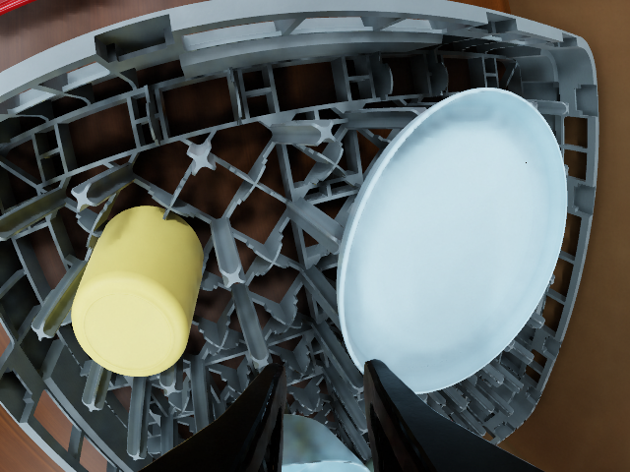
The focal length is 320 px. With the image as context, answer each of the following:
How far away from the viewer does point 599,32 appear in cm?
16.5

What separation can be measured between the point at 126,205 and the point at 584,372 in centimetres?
50.7

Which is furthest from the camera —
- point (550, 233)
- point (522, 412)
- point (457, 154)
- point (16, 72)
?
point (522, 412)

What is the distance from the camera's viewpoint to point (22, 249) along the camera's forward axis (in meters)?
0.159

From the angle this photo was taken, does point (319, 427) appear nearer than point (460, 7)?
No

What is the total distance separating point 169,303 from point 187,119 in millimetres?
129

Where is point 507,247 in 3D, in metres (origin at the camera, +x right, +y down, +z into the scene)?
(0.133, 0.008, 0.195)

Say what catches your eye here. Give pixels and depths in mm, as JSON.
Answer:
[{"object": "gray dishwasher rack", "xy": [540, 50], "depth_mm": 201}, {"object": "yellow cup", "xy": [128, 296], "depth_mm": 115}, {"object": "light blue plate", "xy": [486, 162], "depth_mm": 165}]

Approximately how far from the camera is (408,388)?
66 mm

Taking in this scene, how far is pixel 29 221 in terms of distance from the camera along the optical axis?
117mm

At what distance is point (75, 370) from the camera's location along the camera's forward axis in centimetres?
18.6

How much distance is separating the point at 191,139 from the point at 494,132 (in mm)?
191

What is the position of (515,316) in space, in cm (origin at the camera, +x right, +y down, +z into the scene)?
(15.4, 6.2, 20.8)

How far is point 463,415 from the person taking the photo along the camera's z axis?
1.113 feet

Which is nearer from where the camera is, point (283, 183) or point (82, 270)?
point (82, 270)

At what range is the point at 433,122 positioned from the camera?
14.4cm

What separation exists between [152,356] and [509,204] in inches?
8.75

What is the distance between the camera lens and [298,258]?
0.822 ft
